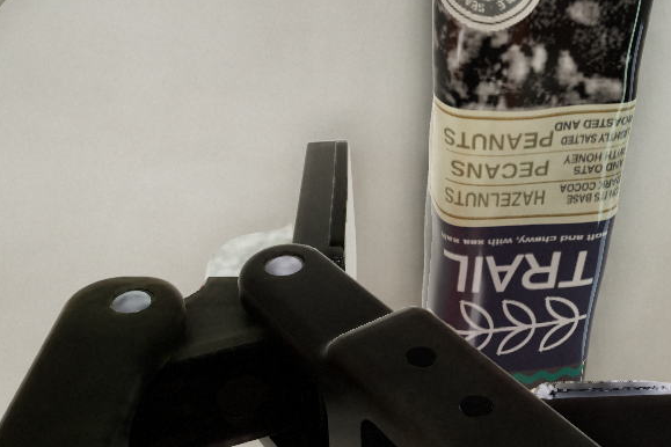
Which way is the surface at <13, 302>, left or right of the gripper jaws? Left!
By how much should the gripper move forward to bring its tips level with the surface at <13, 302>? 1.7 centimetres from the fingertips.
